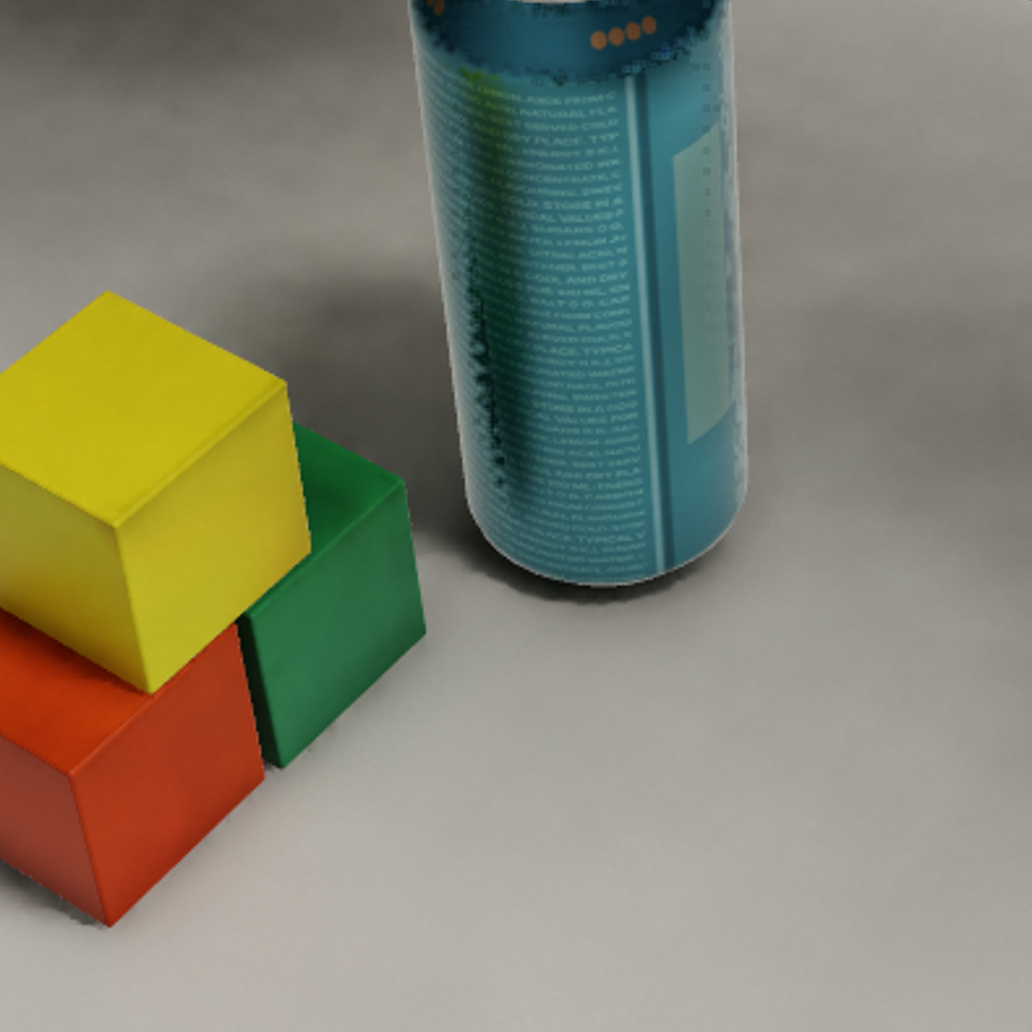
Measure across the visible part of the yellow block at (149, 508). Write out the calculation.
Physical span ≈ 6.8 cm
Opposite edges: (17, 360), (242, 612)
Span in pixels = √((242 - 17)² + (612 - 360)²) = 338 px
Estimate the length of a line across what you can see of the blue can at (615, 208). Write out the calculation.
Physical span ≈ 6.4 cm
Opposite edges: (434, 216), (738, 204)
Span in pixels = √((738 - 434)² + (216 - 204)²) = 304 px
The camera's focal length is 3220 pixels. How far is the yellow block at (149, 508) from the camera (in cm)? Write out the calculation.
Depth = focal length × physical span / span in pixels = 3220 × 6.8 / 338 = 64.8 cm
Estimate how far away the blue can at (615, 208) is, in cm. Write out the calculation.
Depth = focal length × physical span / span in pixels = 3220 × 6.4 / 304 = 67.8 cm
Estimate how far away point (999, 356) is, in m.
0.78
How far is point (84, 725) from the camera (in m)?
0.64
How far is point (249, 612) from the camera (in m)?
0.66
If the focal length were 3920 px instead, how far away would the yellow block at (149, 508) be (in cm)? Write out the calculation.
Depth = focal length × physical span / span in pixels = 3920 × 6.8 / 338 = 78.9 cm
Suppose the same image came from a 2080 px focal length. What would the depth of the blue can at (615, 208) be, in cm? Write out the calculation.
Depth = focal length × physical span / span in pixels = 2080 × 6.4 / 304 = 43.8 cm
